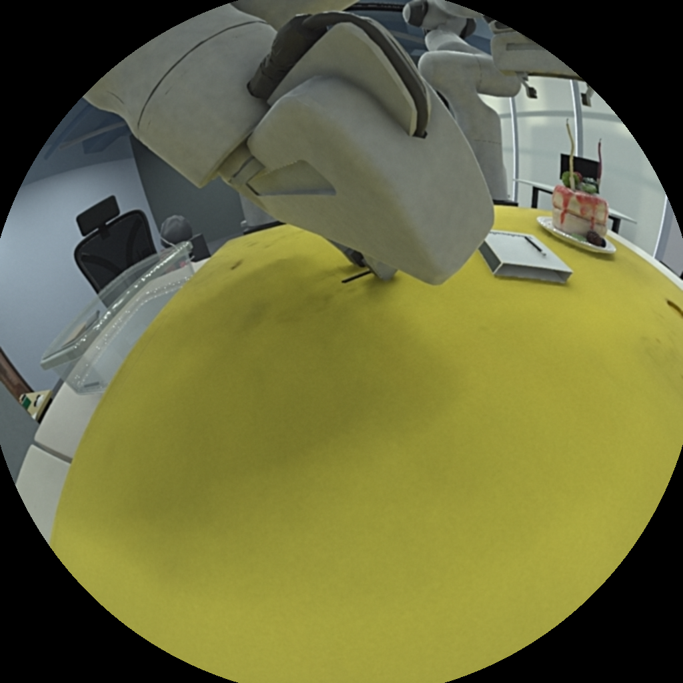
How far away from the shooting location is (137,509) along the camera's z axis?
0.06m

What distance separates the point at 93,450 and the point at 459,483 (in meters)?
0.19

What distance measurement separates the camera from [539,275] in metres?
0.14

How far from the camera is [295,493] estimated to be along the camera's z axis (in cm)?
6.8

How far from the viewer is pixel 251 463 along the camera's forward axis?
0.08 metres

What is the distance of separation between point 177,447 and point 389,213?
0.391 ft

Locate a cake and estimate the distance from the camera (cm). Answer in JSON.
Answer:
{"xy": [585, 212], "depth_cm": 15.4}

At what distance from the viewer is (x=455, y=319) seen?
0.392 ft

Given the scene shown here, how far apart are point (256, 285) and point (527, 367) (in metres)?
0.20

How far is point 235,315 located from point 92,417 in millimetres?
136

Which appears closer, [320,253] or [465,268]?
[465,268]

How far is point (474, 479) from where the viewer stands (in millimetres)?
61

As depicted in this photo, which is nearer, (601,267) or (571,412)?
(571,412)

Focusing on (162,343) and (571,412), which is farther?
(162,343)

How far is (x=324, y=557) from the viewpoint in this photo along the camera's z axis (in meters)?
0.05

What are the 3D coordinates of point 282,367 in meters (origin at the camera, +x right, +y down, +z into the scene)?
(-0.028, 0.012, 0.113)

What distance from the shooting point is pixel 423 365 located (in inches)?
3.97

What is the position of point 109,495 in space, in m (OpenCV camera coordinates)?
(-0.111, 0.074, 0.063)
